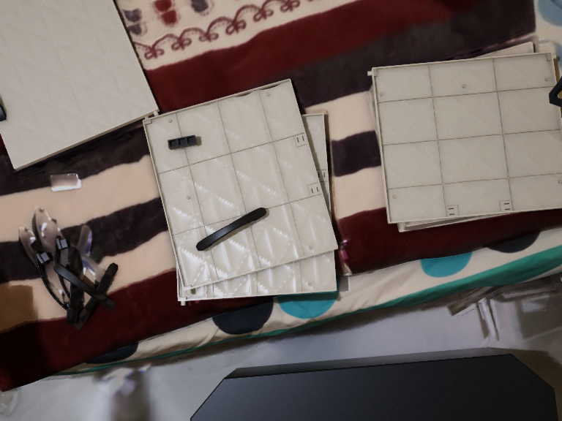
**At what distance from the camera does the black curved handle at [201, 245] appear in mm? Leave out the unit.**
1092

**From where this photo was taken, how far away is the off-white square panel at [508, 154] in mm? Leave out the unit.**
1099

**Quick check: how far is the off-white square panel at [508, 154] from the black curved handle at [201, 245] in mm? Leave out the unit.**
488

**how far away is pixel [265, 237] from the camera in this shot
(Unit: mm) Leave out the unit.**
1104

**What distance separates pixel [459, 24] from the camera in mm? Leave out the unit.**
1146

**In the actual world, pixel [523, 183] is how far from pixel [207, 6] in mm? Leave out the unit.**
570

